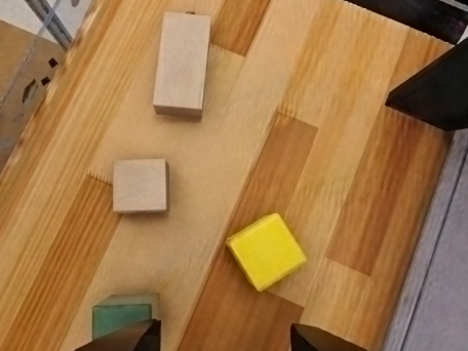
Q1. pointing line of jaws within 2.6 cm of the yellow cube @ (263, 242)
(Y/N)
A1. N

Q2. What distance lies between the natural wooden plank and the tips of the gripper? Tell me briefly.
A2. About 16.6 cm from the natural wooden plank.

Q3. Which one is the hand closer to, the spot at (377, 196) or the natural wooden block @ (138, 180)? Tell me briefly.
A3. The natural wooden block @ (138, 180), it's closer.

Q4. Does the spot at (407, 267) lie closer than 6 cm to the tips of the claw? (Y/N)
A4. N

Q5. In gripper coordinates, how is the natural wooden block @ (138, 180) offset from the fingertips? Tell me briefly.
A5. Shift 4.7 cm left, 7.6 cm up and 4.2 cm forward.

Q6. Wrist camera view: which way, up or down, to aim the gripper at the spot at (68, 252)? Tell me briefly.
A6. Move the hand up.

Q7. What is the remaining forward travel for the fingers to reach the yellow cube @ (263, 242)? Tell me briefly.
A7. 2.8 cm.

